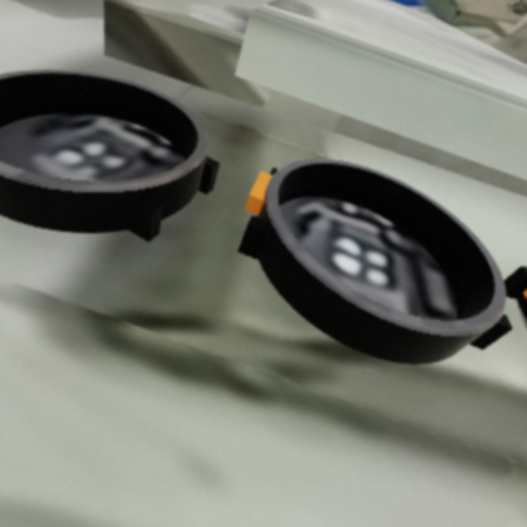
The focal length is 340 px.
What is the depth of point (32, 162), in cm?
6.8
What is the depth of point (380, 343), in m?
0.051
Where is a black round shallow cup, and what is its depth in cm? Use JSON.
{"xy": [408, 244], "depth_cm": 8.1}
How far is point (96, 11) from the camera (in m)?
0.170
